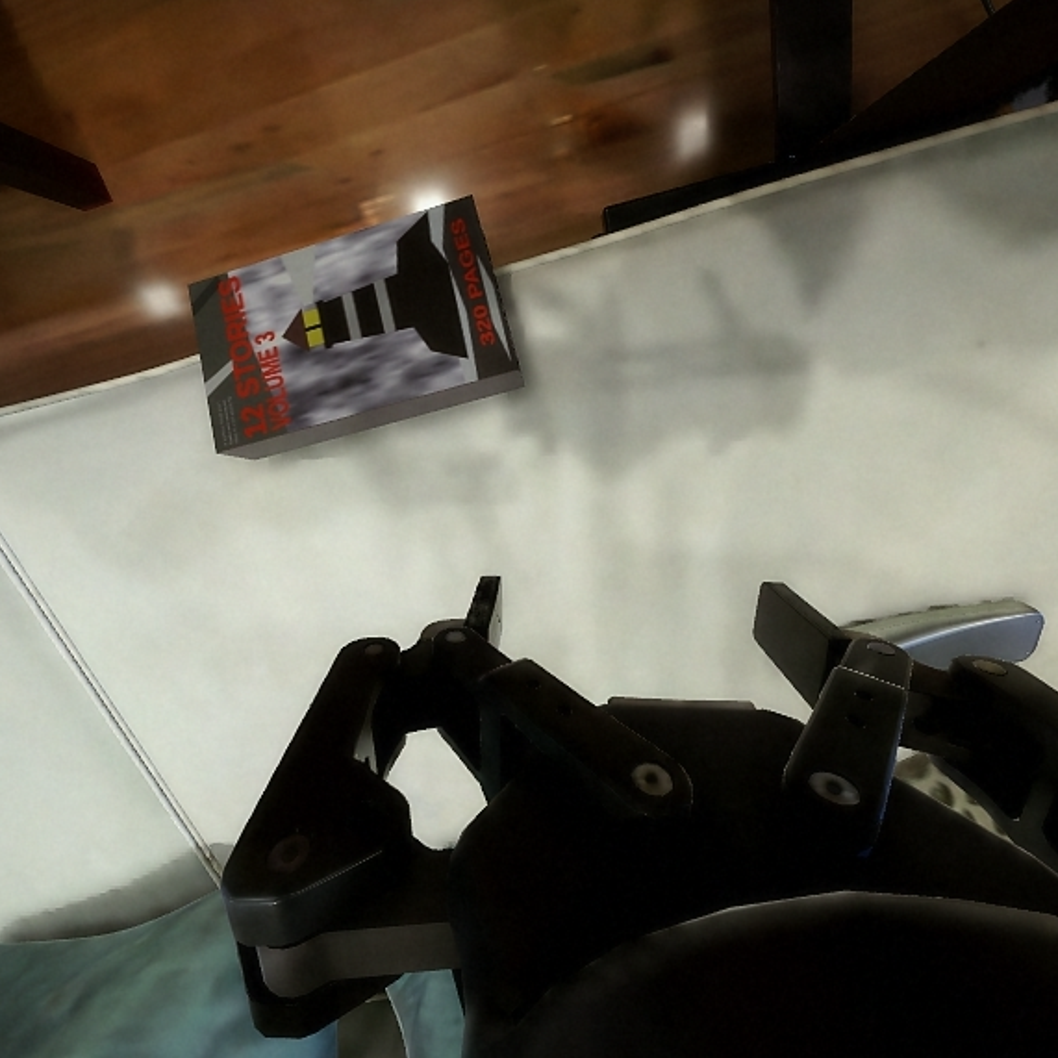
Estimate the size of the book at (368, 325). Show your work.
Real size ≈ 17.1 cm
Edge pixels: (202, 371), (498, 290)
Size in pixels = √((498 - 202)² + (371 - 290)²) = 307 px
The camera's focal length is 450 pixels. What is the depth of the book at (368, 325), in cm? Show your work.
Distance = focal length · real size / size in pixels = 450 · 17.1 / 307 = 25.1 cm
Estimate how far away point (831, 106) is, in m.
0.522
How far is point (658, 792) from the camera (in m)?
0.063
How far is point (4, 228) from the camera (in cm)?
69.3
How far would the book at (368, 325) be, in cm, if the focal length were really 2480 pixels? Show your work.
Distance = focal length · real size / size in pixels = 2480 · 17.1 / 307 = 138.1 cm
